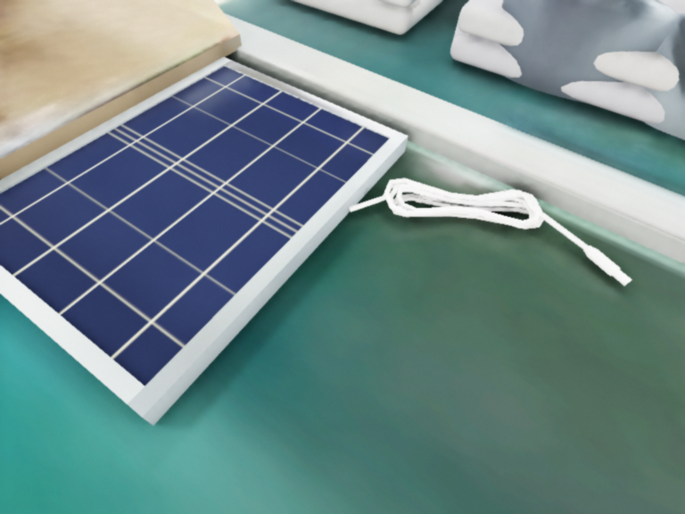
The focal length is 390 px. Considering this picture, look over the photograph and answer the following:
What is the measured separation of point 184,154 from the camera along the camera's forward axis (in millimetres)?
244

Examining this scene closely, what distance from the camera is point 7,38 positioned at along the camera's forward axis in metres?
0.30

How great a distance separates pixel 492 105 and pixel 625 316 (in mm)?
172

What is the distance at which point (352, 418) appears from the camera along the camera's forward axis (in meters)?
0.17

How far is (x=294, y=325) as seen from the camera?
0.628 feet

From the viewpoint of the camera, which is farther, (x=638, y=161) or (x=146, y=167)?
(x=638, y=161)

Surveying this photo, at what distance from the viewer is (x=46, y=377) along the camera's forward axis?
0.17 metres

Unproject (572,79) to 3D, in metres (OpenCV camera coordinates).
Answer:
(0.169, -0.130, 0.288)

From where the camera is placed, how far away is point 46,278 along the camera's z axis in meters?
0.19

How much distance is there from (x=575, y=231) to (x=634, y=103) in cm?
12.2

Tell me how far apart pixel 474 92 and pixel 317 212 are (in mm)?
175

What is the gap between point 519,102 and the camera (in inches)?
11.66

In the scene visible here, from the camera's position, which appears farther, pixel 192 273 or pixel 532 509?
pixel 192 273

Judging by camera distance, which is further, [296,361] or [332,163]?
[332,163]

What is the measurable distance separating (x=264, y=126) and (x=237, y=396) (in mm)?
177

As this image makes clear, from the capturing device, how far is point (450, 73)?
1.038 feet

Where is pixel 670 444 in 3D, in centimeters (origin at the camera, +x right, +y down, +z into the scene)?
(13.9, 8.0, 16.6)

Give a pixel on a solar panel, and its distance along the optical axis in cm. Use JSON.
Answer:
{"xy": [136, 286], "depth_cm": 18.6}
